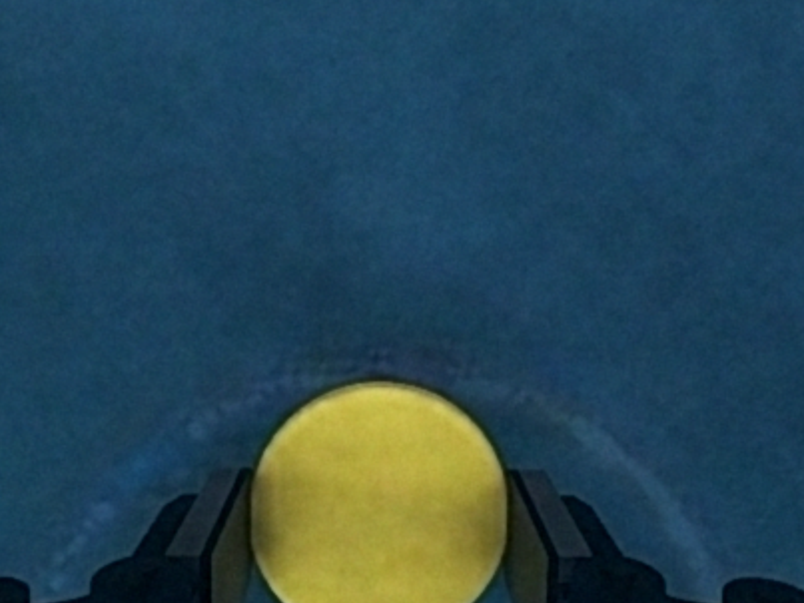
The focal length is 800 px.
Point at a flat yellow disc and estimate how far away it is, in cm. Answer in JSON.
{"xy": [388, 552], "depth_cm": 14.8}
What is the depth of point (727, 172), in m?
0.231
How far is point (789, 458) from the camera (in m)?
0.240
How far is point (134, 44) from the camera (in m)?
0.220
